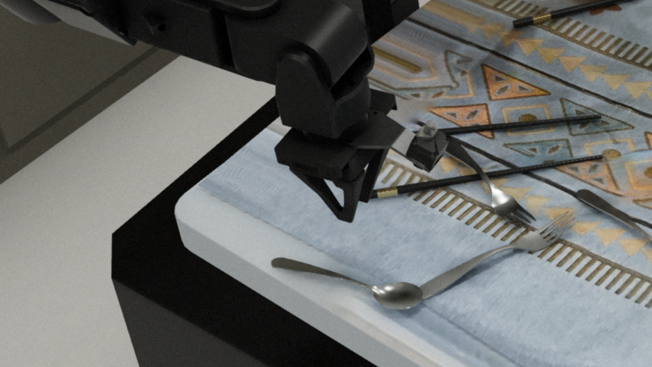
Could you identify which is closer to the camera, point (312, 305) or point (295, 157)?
point (295, 157)

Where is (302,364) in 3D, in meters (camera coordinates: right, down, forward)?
(-0.030, 0.228, 2.300)

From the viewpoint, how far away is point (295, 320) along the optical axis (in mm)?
2358

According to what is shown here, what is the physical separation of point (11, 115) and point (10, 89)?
0.155 ft

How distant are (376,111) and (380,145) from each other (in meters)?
0.046

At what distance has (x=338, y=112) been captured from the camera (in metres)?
1.492

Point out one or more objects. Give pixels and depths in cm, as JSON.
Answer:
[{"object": "black chopstick", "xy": [412, 187], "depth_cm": 176.2}, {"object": "silver fork", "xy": [448, 278], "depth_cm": 166.3}, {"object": "silver spoon", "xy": [396, 298], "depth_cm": 166.5}]

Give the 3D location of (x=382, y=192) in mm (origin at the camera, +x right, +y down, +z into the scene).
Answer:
(55, 8, 1763)

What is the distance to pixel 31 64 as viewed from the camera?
9.668ft

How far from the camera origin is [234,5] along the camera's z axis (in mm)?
1488

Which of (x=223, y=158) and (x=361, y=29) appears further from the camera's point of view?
(x=223, y=158)

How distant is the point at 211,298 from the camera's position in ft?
7.903

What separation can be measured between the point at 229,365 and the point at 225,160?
0.354 m

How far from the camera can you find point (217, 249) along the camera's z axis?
1764 mm

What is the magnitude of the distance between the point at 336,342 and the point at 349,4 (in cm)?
44.0

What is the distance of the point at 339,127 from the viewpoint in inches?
59.01

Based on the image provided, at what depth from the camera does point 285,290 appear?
5.607 feet

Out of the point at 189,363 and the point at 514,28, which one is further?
the point at 189,363
